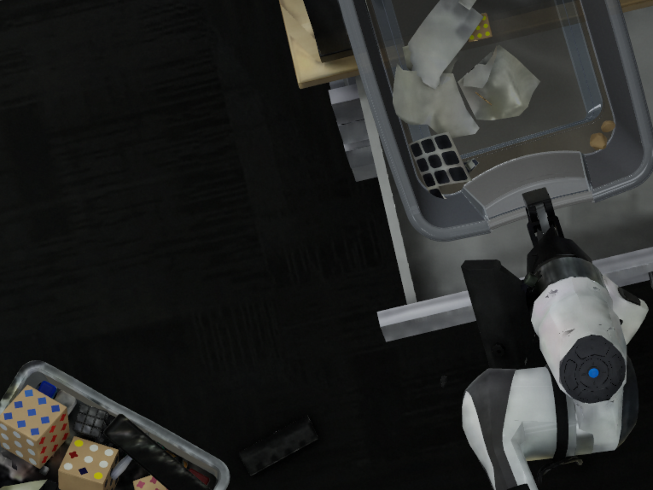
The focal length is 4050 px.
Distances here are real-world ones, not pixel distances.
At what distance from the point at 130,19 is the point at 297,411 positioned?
1.992 feet

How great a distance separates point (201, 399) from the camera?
5.630m

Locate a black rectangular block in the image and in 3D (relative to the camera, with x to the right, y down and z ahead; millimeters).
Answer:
(287, 437), at (-54, 266, 5598)

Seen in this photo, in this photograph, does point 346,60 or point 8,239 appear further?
point 8,239

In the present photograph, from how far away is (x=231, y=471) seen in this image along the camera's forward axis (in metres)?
5.611

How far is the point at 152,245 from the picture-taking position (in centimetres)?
566.9

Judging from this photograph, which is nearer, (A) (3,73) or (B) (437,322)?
(B) (437,322)

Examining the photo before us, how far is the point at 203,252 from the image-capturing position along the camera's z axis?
18.578 ft

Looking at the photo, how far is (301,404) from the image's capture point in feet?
18.437

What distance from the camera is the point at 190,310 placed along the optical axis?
18.539 feet

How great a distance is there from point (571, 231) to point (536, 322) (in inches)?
26.13

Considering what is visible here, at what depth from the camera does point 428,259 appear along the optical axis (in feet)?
16.196

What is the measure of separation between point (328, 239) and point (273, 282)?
97mm

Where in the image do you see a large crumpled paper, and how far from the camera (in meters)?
(422, 104), 4.773 meters

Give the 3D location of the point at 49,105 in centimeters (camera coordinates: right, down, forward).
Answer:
(-39.0, -19.7, 571.0)

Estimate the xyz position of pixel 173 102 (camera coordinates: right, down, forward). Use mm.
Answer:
(-215, -201, 5700)

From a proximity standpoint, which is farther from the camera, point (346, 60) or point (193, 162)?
point (193, 162)

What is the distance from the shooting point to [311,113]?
568.4 cm

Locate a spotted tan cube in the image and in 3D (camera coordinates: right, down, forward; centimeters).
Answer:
(84, 463), at (-32.8, 29.7, 549.7)

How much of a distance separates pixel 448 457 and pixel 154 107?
25.45 inches
